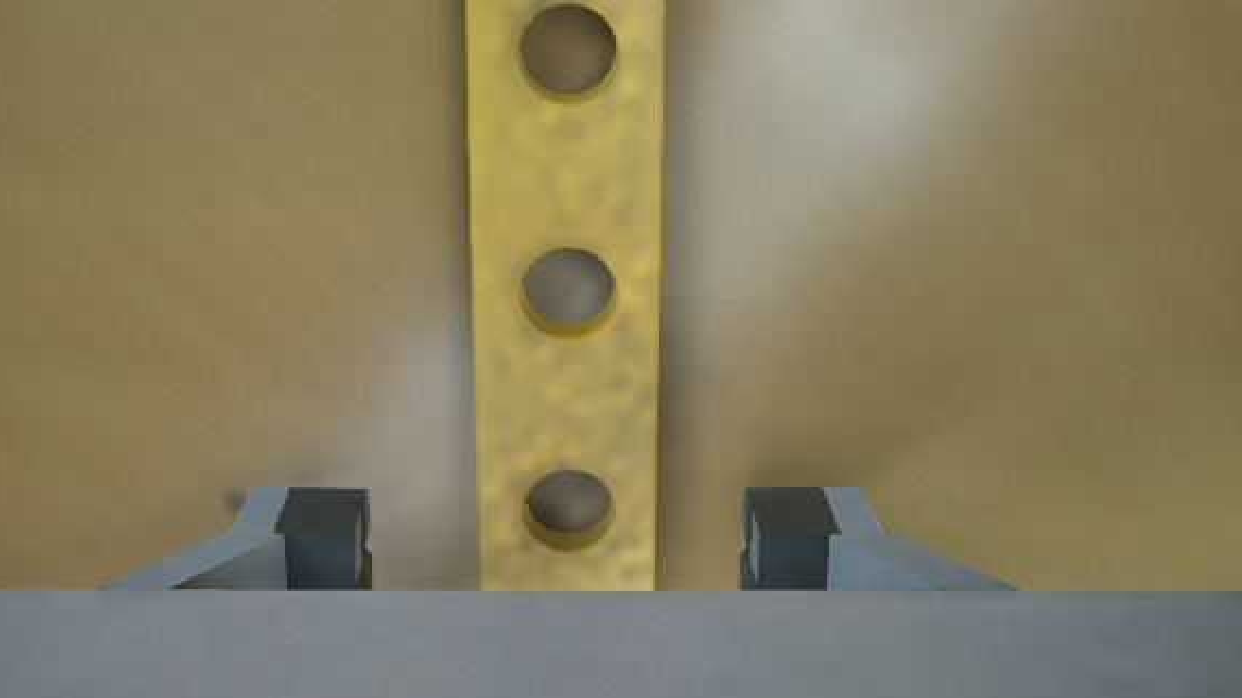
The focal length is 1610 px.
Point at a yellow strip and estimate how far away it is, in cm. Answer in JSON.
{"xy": [531, 381], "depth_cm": 20.7}
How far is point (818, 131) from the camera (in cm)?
20.2
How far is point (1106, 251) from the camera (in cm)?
20.7
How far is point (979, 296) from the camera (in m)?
0.209
